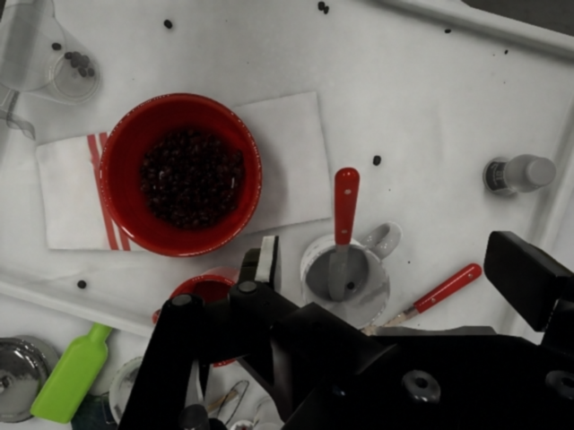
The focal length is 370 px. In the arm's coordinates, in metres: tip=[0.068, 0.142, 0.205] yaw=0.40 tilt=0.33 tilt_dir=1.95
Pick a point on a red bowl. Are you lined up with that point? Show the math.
Red bowl: at (173, 118)
Spot straight below the gripper: (342, 223)
Error right in the picture ~ -0.166 m
Error up in the picture ~ 0.109 m
Picture right, in the arm's axes = (cos(yaw), sin(yaw)) = (cos(0.40), sin(0.40)) = (0.921, 0.389)
Picture up, in the arm's axes = (-sin(yaw), cos(yaw)) = (-0.389, 0.921)
Move = error right * picture right + error up * picture up = -0.166 * (0.921, 0.389) + 0.109 * (-0.389, 0.921) = (-0.195, 0.036) m
Goal = tip + move = (0.068, 0.142) + (-0.195, 0.036) = (-0.127, 0.178) m
Distance to move = sqrt((-0.195)**2 + 0.036**2) = 0.198 m
Lined up (within 0.02 m)? 0.198 >= 0.02, so no
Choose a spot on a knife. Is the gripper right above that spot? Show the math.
Knife: at (351, 192)
Spot straight below the gripper: (342, 223)
Error right in the picture ~ 0.003 m
Error up in the picture ~ 0.025 m
Picture right, in the arm's axes = (cos(yaw), sin(yaw)) = (cos(0.40), sin(0.40)) = (0.921, 0.389)
Picture up, in the arm's axes = (-sin(yaw), cos(yaw)) = (-0.389, 0.921)
Move = error right * picture right + error up * picture up = 0.003 * (0.921, 0.389) + 0.025 * (-0.389, 0.921) = (-0.007, 0.024) m
Goal = tip + move = (0.068, 0.142) + (-0.007, 0.024) = (0.061, 0.166) m
Distance to move = sqrt((-0.007)**2 + 0.024**2) = 0.025 m
Lined up (within 0.02 m)? 0.025 >= 0.02, so no
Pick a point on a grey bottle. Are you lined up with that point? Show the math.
Grey bottle: at (500, 182)
Spot straight below the gripper: (342, 223)
Error right in the picture ~ 0.182 m
Error up in the picture ~ 0.033 m
Picture right, in the arm's axes = (cos(yaw), sin(yaw)) = (cos(0.40), sin(0.40)) = (0.921, 0.389)
Picture up, in the arm's axes = (-sin(yaw), cos(yaw)) = (-0.389, 0.921)
Move = error right * picture right + error up * picture up = 0.182 * (0.921, 0.389) + 0.033 * (-0.389, 0.921) = (0.155, 0.101) m
Goal = tip + move = (0.068, 0.142) + (0.155, 0.101) = (0.223, 0.243) m
Distance to move = sqrt(0.155**2 + 0.101**2) = 0.185 m
Lined up (within 0.02 m)? 0.185 >= 0.02, so no
